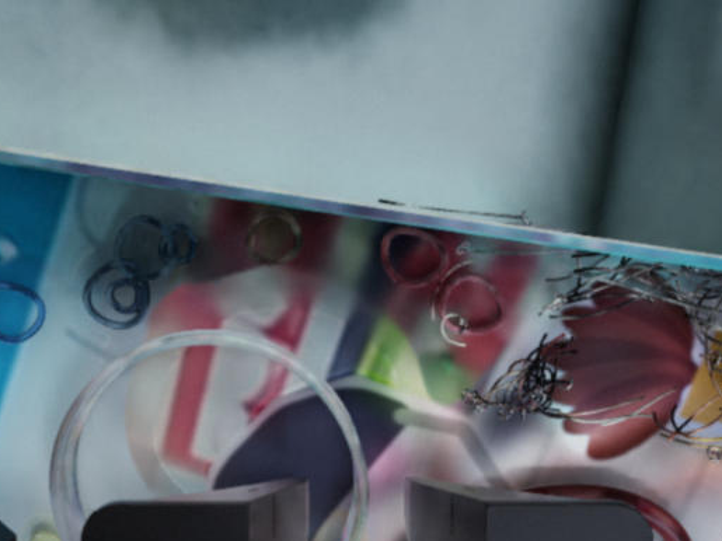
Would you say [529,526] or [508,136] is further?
[508,136]

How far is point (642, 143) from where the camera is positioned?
17.9cm

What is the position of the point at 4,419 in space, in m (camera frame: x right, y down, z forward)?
(-0.101, 0.042, 0.205)

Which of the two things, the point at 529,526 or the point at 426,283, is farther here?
the point at 426,283

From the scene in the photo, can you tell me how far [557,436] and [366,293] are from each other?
0.068 meters

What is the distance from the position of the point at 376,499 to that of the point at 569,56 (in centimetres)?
13.2

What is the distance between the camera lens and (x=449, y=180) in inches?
7.73

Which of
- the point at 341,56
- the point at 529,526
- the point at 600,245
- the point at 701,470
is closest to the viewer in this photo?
the point at 600,245

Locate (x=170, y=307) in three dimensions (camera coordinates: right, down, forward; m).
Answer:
(-0.053, 0.010, 0.202)

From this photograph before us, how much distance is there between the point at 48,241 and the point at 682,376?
0.588ft

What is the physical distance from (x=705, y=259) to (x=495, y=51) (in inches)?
4.31

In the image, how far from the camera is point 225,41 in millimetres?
190

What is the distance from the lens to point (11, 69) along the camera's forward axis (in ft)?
0.620

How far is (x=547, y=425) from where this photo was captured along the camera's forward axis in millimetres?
209

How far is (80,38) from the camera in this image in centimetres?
18.9

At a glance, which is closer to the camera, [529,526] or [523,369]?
[529,526]

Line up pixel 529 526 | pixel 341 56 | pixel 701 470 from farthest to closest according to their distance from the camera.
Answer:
pixel 701 470 > pixel 341 56 > pixel 529 526

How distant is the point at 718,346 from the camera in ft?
0.681

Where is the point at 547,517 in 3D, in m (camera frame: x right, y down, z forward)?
(0.032, 0.042, 0.127)

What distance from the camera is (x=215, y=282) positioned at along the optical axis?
201mm

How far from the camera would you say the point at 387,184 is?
0.196 meters

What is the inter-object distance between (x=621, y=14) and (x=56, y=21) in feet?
0.479

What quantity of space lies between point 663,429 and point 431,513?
0.273 feet
